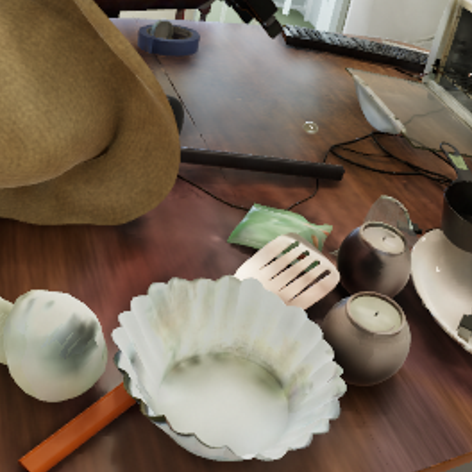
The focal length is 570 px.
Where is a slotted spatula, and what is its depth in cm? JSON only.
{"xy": [270, 283], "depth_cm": 48.0}
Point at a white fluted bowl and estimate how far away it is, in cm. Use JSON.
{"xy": [229, 335], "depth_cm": 42.1}
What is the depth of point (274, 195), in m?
0.620
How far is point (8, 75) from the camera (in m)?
0.393
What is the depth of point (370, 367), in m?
0.395
